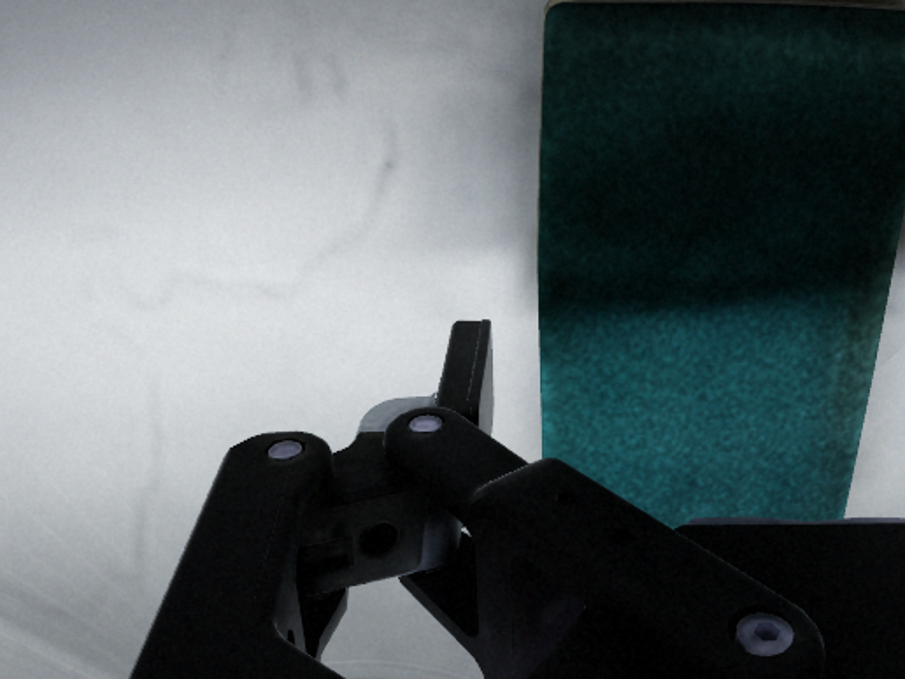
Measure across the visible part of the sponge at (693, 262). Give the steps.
Physical span ≈ 7.1 cm
Endpoints: (536, 257), (892, 270)
Span in pixels = √((892 − 536)² + (270 − 257)²) = 356 px
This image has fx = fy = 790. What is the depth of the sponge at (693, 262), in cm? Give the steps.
Distance = focal length × physical span / span in pixels = 790 × 7.1 / 356 = 15.8 cm
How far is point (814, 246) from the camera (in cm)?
15.5
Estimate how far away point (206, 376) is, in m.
0.186
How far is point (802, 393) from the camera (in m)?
0.169
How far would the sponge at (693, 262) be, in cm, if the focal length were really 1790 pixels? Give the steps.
Distance = focal length × physical span / span in pixels = 1790 × 7.1 / 356 = 35.7 cm
